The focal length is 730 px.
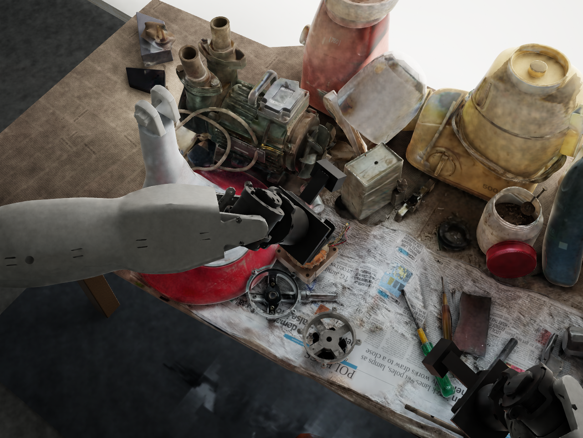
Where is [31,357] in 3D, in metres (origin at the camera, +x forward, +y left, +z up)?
(1.913, 0.681, -0.363)

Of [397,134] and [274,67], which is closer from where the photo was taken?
[397,134]

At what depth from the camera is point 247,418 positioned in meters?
1.82

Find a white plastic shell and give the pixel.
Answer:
[388,88]

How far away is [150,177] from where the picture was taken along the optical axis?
1119mm

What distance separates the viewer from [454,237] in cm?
122.3

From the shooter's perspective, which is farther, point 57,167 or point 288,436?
point 288,436

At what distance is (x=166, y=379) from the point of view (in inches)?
73.77

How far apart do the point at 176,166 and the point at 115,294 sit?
100.7 centimetres

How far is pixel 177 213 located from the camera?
0.87 metres

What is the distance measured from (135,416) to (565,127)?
124.7 centimetres

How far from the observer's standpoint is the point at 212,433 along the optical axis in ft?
5.91

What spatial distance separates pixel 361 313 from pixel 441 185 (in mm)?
283

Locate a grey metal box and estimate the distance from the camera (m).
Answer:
(360,195), 1.186 m

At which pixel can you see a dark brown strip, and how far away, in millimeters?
(471, 305), 1152 millimeters

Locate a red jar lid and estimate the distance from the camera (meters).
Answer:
(514, 257), 1.131 meters

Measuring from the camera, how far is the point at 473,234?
1.23 metres

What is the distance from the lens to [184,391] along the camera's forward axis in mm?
1856

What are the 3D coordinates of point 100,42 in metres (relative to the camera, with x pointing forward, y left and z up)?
(2.472, 0.646, 0.597)

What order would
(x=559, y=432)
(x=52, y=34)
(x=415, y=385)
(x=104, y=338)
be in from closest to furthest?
(x=559, y=432)
(x=415, y=385)
(x=104, y=338)
(x=52, y=34)

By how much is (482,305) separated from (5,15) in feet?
6.84
